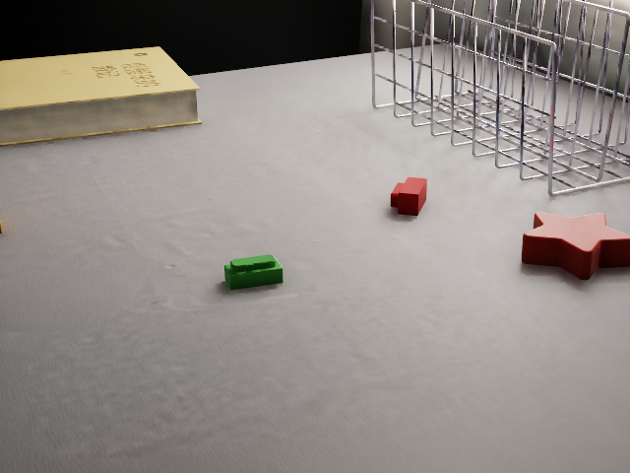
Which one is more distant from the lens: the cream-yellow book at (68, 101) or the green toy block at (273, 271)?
The cream-yellow book

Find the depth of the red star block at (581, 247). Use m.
Roughly 0.581 m

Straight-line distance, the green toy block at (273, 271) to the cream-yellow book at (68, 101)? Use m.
Roughly 0.320 m

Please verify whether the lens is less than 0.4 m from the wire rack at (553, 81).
No

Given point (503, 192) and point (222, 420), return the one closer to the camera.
Point (222, 420)

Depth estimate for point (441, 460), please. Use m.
Roughly 0.430 m

